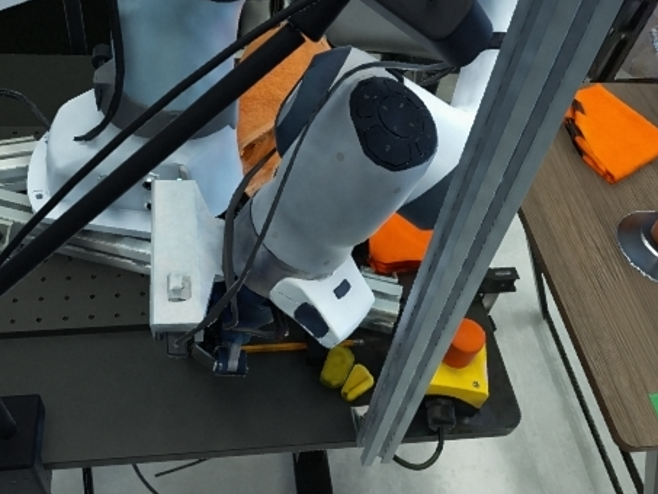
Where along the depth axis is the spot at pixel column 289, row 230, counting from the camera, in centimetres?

~50.0 cm

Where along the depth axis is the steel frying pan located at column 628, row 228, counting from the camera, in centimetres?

~96.6 cm

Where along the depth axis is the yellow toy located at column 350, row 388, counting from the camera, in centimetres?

~70.1 cm

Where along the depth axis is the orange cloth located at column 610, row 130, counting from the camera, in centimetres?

~109.3 cm

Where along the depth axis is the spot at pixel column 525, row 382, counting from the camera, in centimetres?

~162.1 cm

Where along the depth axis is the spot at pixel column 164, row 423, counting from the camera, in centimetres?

~66.1 cm

